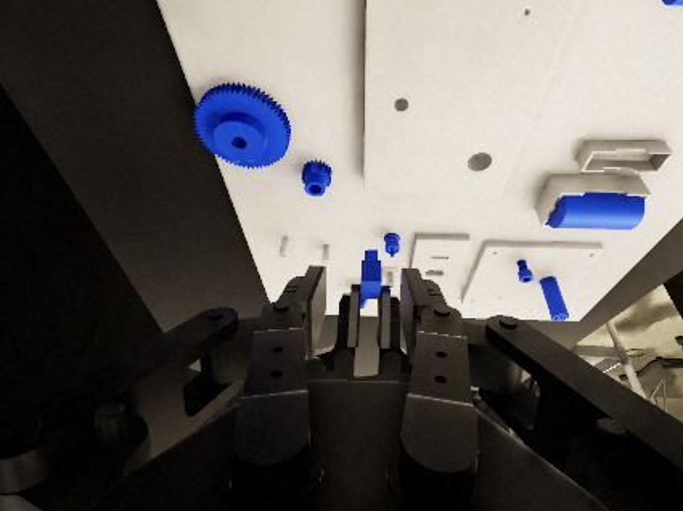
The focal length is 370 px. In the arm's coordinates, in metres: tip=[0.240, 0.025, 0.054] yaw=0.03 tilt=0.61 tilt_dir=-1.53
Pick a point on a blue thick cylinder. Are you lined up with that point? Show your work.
Blue thick cylinder: at (625, 209)
Going straight down, the gripper lands at: (367, 116)
Error right in the image ≈ 0.190 m
Error up in the image ≈ -0.063 m
Image right, in the arm's axes = (cos(yaw), sin(yaw)) = (cos(0.03), sin(0.03)) = (1.000, 0.030)
Image up, in the arm's axes = (-sin(yaw), cos(yaw)) = (-0.030, 1.000)
Move = error right · image right + error up · image up = 0.190 · (1.000, 0.030) + (-0.063) · (-0.030, 1.000) = (0.192, -0.057) m
New position = tip + move = (0.240, 0.025) + (0.192, -0.057) = (0.432, -0.032) m
Distance to move = √(0.192² + (-0.057)²) = 0.200 m
Lined up (within 0.02 m)? 0.200 ≥ 0.02, so no
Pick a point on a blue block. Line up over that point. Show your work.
Blue block: at (373, 269)
Going straight down, the gripper lands at: (367, 116)
Error right in the image ≈ 0.006 m
Error up in the image ≈ -0.053 m
Image right, in the arm's axes = (cos(yaw), sin(yaw)) = (cos(0.03), sin(0.03)) = (1.000, 0.030)
Image up, in the arm's axes = (-sin(yaw), cos(yaw)) = (-0.030, 1.000)
Move = error right · image right + error up · image up = 0.006 · (1.000, 0.030) + (-0.053) · (-0.030, 1.000) = (0.008, -0.053) m
New position = tip + move = (0.240, 0.025) + (0.008, -0.053) = (0.248, -0.028) m
Distance to move = √(0.008² + (-0.053)²) = 0.054 m
Lined up before the move (within 0.02 m)? 0.054 ≥ 0.02, so no
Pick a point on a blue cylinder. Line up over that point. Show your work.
Blue cylinder: at (547, 288)
Going straight down, the gripper lands at: (367, 116)
Error right in the image ≈ 0.183 m
Error up in the image ≈ -0.189 m
Image right, in the arm's axes = (cos(yaw), sin(yaw)) = (cos(0.03), sin(0.03)) = (1.000, 0.030)
Image up, in the arm's axes = (-sin(yaw), cos(yaw)) = (-0.030, 1.000)
Move = error right · image right + error up · image up = 0.183 · (1.000, 0.030) + (-0.189) · (-0.030, 1.000) = (0.189, -0.184) m
New position = tip + move = (0.240, 0.025) + (0.189, -0.184) = (0.429, -0.159) m
Distance to move = √(0.189² + (-0.184)²) = 0.264 m
Lined up before the move (within 0.02 m)? 0.264 ≥ 0.02, so no
